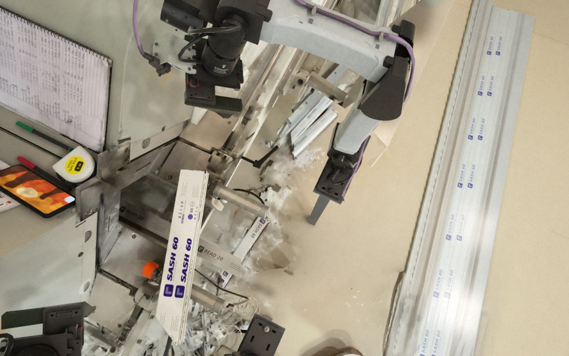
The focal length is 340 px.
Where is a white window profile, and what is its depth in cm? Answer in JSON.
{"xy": [170, 315], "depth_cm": 74.0}
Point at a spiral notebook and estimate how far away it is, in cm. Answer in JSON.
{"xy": [31, 80], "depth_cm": 70.7}
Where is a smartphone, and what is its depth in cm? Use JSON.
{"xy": [41, 190], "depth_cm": 68.1}
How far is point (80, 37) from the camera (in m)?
0.641
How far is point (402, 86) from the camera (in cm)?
46.8
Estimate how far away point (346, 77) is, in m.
2.019
